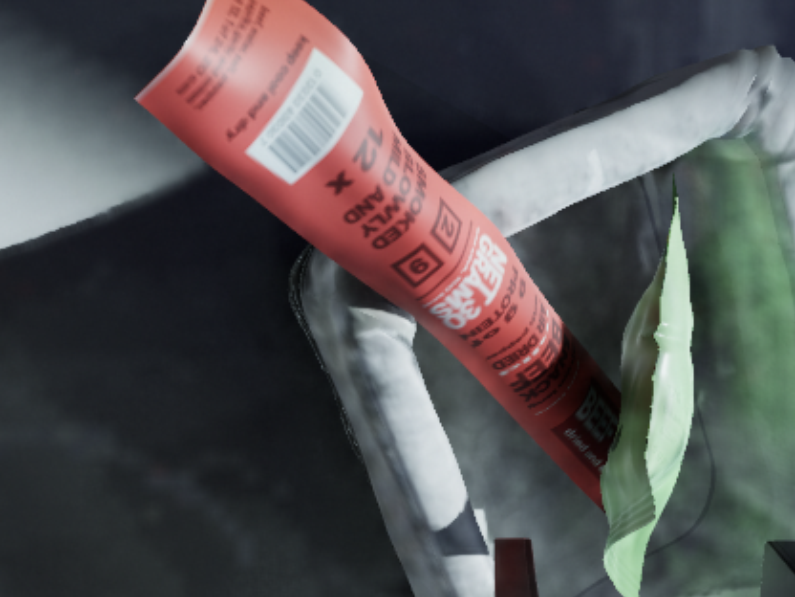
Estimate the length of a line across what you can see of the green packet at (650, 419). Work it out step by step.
Physical size: about 10.7 cm
Edge pixels: (622, 595), (680, 233)
Size in pixels = sqrt((680 - 622)^2 + (595 - 233)^2) = 367 px
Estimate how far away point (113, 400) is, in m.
0.260
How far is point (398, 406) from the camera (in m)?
0.205
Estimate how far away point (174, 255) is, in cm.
25.8
